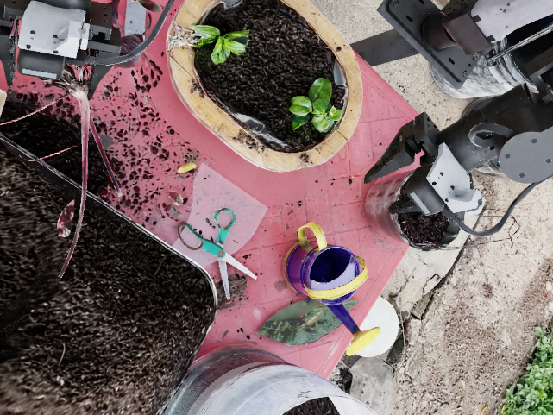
**What is the distance between the camera and the uprooted purple plant at column 72, row 86? Use millimeters. Leave out the unit.**
704

**How far from the camera would you say the green seedling at column 301, row 110 is? Use millimeters. Leave out the unit.**
929

**Tell me the distance from the viewpoint to the oval planter at column 248, row 94. Use millimeters. Leave out the unit.**
917

**Quick one: depth of the translucent sheet at column 254, row 210? Use millimeters. Leave out the unit.**
1023

**How far from the camera would you say the point at column 234, row 45 is? Use millimeters. Leave out the unit.**
871

**What's the depth of the point at column 130, row 260 in this frame? Use millimeters. Leave out the unit.**
839

